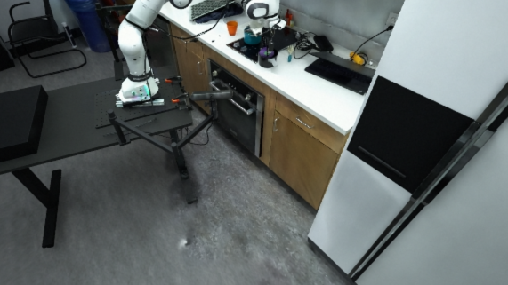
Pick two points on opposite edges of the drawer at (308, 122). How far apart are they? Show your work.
True span ≈ 45.2 cm
Edges: (275, 103), (344, 144)
Apparent span = √((344 − 275)² + (144 − 103)²) = 80 px
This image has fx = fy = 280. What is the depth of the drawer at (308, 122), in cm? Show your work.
Distance = focal length × true span / apparent span = 280 × 45.2 / 80 = 158.2 cm
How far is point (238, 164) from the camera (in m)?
2.262
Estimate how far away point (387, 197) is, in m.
1.062
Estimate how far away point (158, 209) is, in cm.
201.6
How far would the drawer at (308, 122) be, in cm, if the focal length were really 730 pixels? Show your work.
Distance = focal length × true span / apparent span = 730 × 45.2 / 80 = 412.4 cm
